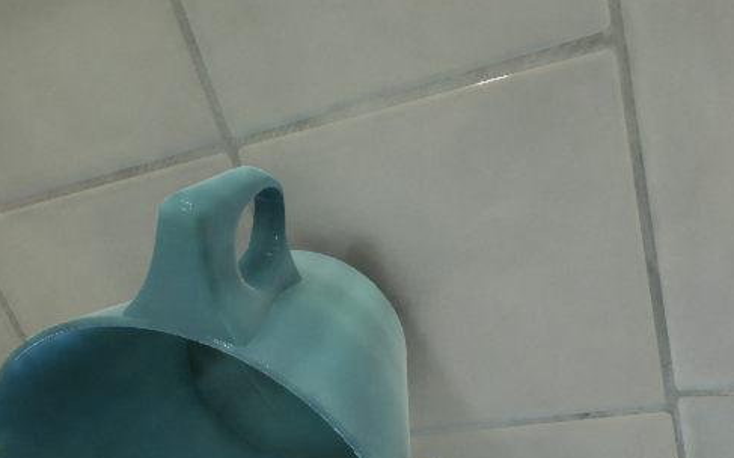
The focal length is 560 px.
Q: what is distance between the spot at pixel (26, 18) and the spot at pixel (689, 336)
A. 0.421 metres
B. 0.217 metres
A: B
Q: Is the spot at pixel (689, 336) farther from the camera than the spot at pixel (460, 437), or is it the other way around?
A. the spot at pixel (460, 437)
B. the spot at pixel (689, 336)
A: A
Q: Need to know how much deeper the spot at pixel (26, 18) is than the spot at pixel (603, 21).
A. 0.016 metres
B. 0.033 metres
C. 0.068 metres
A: B
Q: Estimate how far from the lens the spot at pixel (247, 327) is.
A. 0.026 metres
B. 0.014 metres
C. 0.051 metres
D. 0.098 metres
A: D
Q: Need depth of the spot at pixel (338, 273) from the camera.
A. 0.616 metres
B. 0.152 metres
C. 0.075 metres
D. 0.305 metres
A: B
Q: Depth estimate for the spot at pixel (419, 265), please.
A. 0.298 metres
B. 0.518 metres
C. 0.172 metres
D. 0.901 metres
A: C
